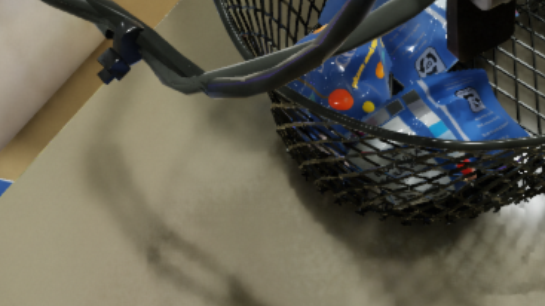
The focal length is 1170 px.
How far from pixel x=107, y=6 is pixel x=400, y=213 (centimetres)? Round it. Number only.

19

What depth would a depth sensor at the camera report for pixel x=207, y=132 (centimetres)? Round it. Number only.

49

depth of pixel x=532, y=238
In centimetres, please. Round it. Number only.

46

Identify the one closer to the camera: pixel x=452, y=36 or pixel x=118, y=36.

pixel x=118, y=36

Pixel x=11, y=256 — depth (centimetres)? Round it. Number only.

47

Estimate depth: pixel x=107, y=6. In centimetres, please. Round it. Number only.

29

Estimate how far from the lens pixel x=400, y=213 is. In centimetres, please. Round it. Number only.

45

